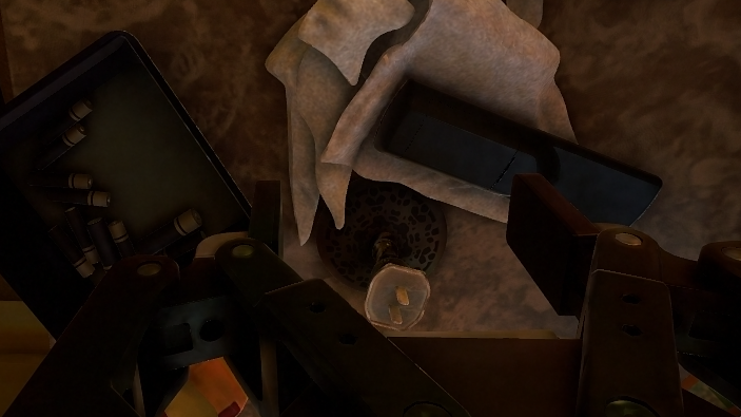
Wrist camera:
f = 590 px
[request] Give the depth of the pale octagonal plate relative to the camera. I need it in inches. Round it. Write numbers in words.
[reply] fourteen inches
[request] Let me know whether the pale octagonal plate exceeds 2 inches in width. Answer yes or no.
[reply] no
